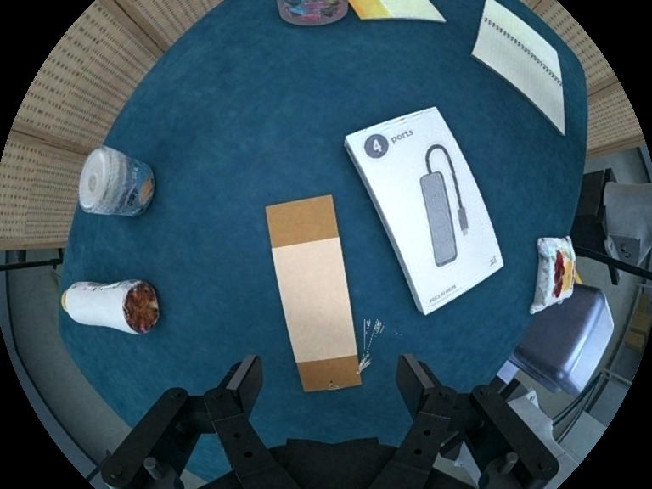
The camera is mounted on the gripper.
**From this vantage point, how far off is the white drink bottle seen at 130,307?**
17.9 cm

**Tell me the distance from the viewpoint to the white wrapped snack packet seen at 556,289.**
19.9 cm

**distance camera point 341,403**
23.6 cm

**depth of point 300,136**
22.4 cm

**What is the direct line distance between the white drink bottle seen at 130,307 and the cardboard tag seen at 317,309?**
20.7 cm

